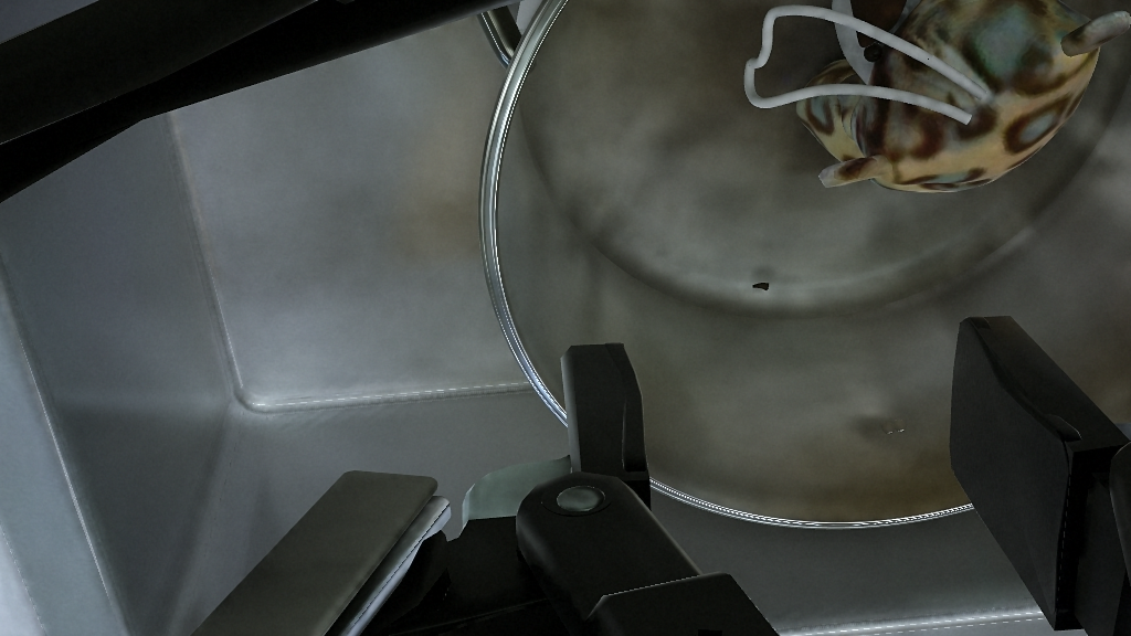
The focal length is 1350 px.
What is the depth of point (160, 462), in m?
0.246
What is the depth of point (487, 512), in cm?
13.5
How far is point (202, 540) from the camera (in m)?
0.261
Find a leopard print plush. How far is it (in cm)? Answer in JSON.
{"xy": [966, 89], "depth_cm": 19.4}
